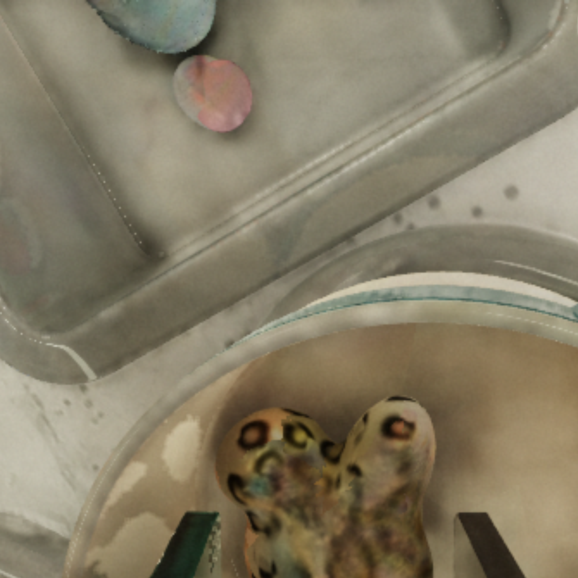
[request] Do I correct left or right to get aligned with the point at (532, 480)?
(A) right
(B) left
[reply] A
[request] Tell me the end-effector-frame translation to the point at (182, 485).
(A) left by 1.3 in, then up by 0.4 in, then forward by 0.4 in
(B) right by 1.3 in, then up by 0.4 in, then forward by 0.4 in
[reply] A
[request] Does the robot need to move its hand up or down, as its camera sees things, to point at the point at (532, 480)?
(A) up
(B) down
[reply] A
